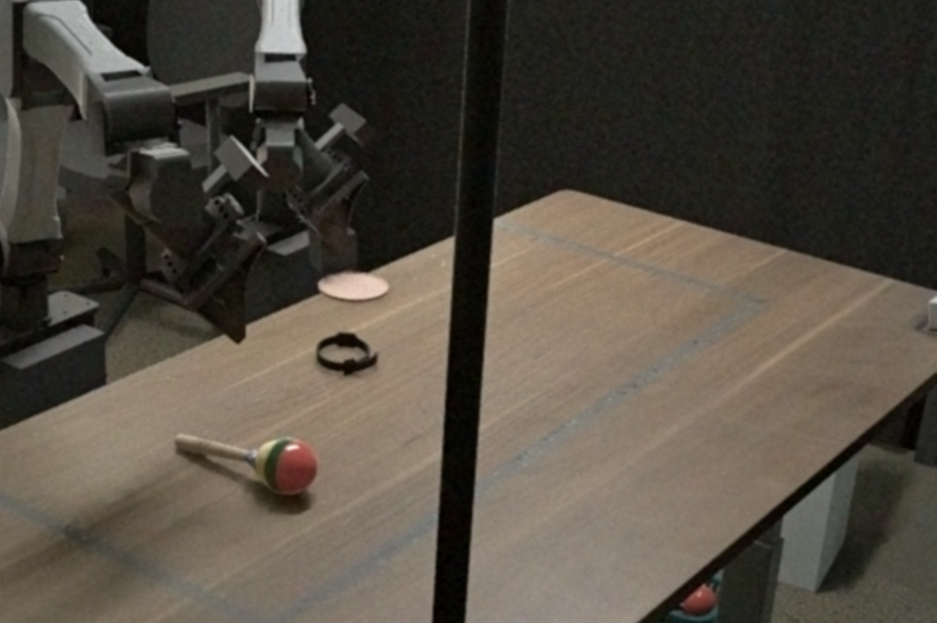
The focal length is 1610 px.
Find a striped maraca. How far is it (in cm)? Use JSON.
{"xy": [296, 470], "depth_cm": 164.6}
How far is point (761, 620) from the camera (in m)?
2.613
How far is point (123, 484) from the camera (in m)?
1.686
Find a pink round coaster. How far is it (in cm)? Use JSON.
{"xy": [364, 290], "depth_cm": 218.2}
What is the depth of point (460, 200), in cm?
94.7
